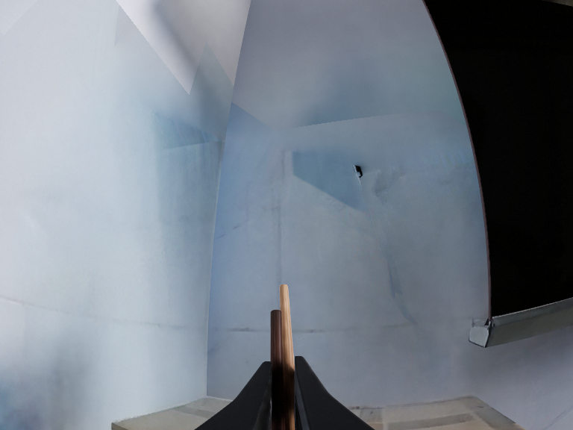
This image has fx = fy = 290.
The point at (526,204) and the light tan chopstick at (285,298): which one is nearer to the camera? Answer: light tan chopstick at (285,298)
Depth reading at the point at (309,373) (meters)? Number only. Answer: 0.081
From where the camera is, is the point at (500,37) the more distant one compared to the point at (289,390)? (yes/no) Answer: Yes.
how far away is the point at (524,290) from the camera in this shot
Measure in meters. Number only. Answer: 0.171
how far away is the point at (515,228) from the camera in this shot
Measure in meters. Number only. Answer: 0.178
